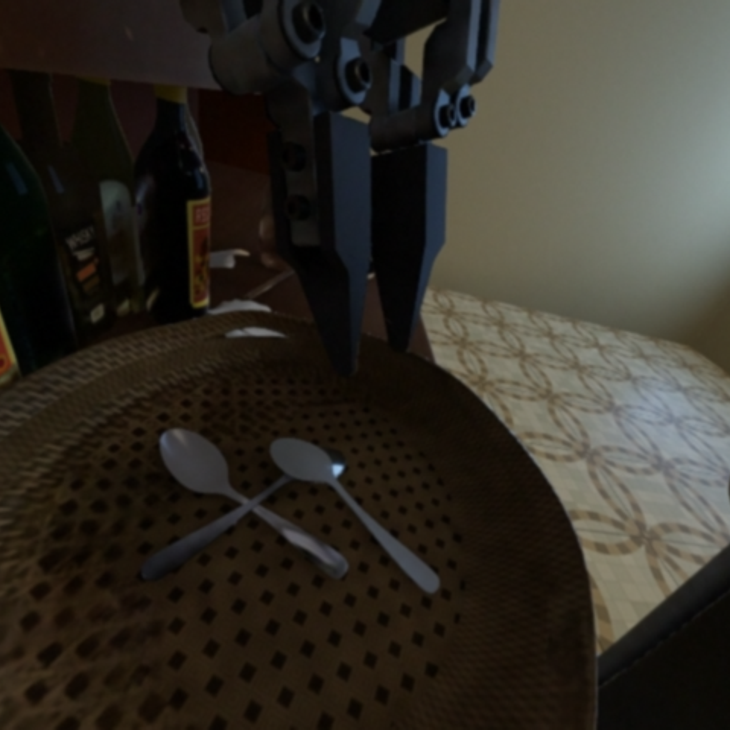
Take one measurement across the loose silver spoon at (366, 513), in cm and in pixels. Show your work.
True size ≈ 18.1 cm
Endpoints: (278, 439), (436, 573)
Size in pixels = √((436 - 278)² + (573 - 439)²) = 207 px
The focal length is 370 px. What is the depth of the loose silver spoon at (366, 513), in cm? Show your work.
Distance from the camera = focal length × true size / size in pixels = 370 × 18.1 / 207 = 32.4 cm
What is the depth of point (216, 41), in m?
0.071
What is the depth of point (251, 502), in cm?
31.0
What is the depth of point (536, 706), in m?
0.216
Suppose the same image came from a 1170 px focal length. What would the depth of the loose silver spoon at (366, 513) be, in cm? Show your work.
Distance from the camera = focal length × true size / size in pixels = 1170 × 18.1 / 207 = 102.3 cm
